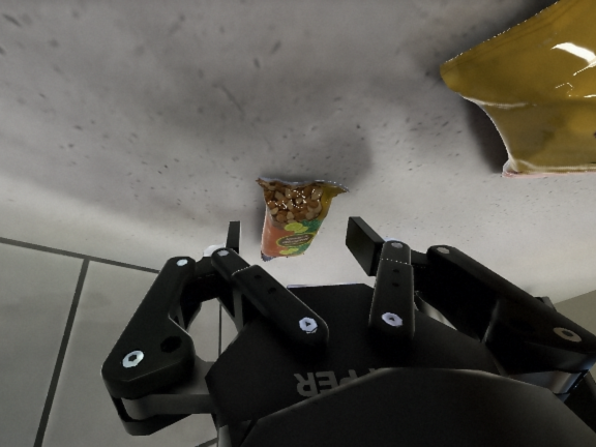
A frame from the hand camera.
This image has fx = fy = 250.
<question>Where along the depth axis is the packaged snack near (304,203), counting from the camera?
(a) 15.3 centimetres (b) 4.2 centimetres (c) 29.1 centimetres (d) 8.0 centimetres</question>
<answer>a</answer>
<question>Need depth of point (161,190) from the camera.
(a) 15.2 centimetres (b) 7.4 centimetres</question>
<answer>a</answer>
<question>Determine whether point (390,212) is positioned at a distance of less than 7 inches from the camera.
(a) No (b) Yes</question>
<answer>a</answer>
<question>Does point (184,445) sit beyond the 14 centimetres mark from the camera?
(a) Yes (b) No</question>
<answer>a</answer>
